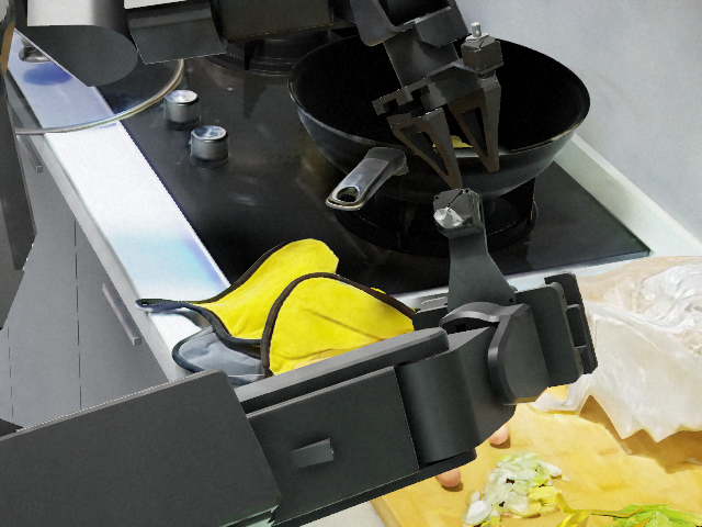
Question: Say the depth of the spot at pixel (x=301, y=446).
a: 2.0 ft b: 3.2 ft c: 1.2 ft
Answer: b

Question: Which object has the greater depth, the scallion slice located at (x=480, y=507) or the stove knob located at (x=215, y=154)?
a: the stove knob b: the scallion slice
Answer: a

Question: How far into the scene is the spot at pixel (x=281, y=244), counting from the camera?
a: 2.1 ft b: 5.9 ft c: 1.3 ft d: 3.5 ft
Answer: b

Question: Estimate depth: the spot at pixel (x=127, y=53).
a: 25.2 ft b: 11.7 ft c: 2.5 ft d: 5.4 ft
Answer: d

